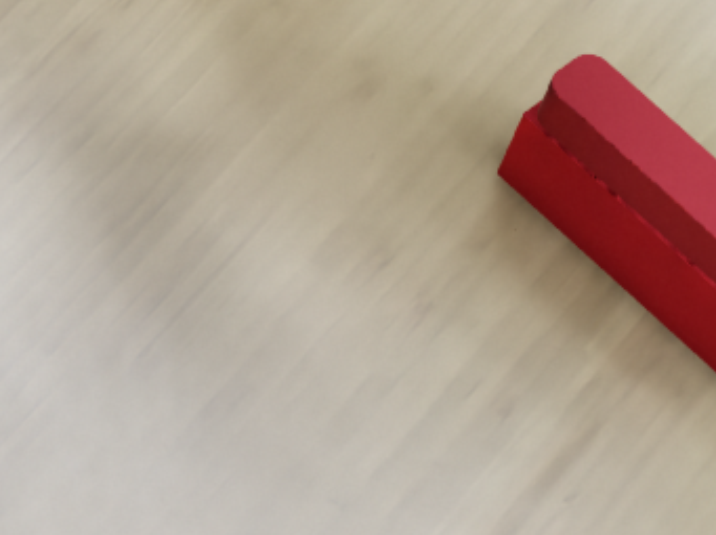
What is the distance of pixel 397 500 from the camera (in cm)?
186.0

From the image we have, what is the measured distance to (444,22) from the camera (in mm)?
1996

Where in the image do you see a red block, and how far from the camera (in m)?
[605, 131], 1.907 m

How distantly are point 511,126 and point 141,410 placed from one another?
20.9 centimetres

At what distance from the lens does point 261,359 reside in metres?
1.881

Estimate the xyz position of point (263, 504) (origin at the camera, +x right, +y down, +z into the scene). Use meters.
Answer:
(-0.034, 0.085, 1.844)

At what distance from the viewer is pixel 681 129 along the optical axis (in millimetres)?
1916

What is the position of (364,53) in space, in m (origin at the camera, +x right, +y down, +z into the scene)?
(0.002, -0.082, 1.977)

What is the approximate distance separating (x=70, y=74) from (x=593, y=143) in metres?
0.198

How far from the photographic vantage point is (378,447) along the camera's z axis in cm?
187.1

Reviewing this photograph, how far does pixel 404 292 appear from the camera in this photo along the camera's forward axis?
191.5 cm

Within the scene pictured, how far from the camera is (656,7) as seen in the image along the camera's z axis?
6.651 feet

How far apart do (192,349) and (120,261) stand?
4.4cm

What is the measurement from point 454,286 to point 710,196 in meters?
0.102

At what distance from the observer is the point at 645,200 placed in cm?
190.7
